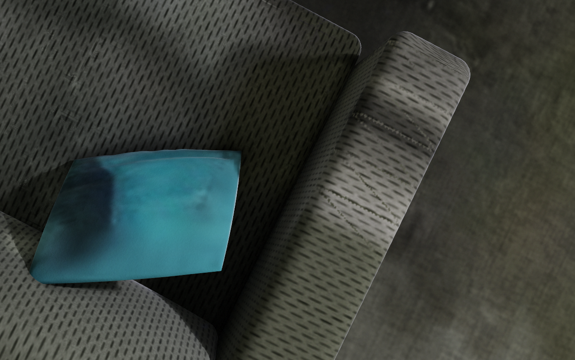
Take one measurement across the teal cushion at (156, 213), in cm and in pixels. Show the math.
True span: about 24.7 cm
Opposite edges: (47, 220), (234, 209)
Apparent span = sqrt((234 - 47)^2 + (220 - 209)^2) = 187 px
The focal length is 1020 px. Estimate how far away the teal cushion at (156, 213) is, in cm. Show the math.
Distance = focal length * true span / apparent span = 1020 * 24.7 / 187 = 134.7 cm
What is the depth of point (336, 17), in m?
1.991
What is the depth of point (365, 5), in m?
2.000
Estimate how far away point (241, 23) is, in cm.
152.2
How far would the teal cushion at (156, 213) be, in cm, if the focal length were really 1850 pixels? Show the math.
Distance = focal length * true span / apparent span = 1850 * 24.7 / 187 = 244.4 cm
